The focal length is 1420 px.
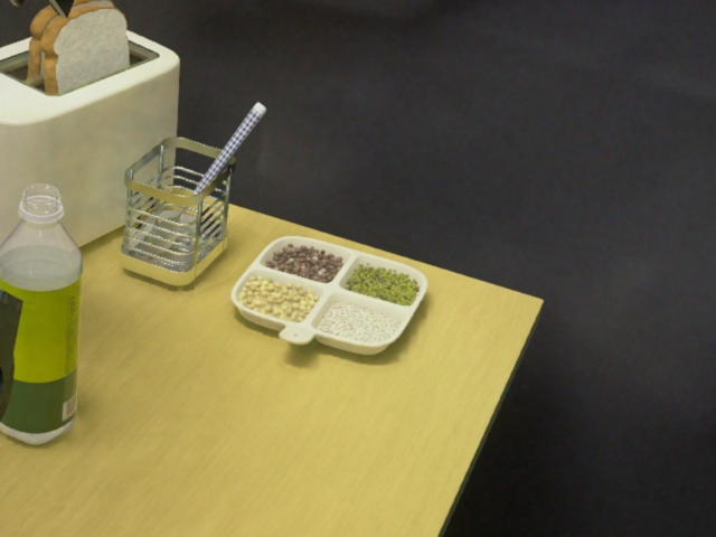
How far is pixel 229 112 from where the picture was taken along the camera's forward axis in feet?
5.104

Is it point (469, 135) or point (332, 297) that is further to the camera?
point (469, 135)

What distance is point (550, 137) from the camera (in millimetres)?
1423

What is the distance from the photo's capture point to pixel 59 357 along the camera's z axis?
1068 millimetres

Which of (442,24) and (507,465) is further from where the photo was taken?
(507,465)

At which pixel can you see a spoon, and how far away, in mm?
(222,162), 1332 mm

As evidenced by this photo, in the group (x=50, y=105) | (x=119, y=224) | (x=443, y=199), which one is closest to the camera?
(x=50, y=105)

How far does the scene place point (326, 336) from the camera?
1251 millimetres

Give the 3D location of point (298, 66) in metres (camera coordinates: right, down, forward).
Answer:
(-0.064, -0.214, 1.512)

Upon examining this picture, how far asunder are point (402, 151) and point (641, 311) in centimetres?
29.8

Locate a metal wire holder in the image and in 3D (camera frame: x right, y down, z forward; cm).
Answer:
[166,266], at (-18.0, -0.2, 133.5)

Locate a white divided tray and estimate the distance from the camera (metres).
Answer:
[365, 294], 1.329 metres

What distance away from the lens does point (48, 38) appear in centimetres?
127.4

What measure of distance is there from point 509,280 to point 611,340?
12.0 centimetres

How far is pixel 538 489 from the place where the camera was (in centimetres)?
161.4

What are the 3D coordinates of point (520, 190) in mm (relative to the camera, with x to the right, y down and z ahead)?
(165, -79, 1441)

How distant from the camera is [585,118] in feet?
4.633

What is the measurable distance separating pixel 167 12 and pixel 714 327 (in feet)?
2.172

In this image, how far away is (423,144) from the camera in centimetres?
148.3

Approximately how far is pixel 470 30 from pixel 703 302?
14.08 inches
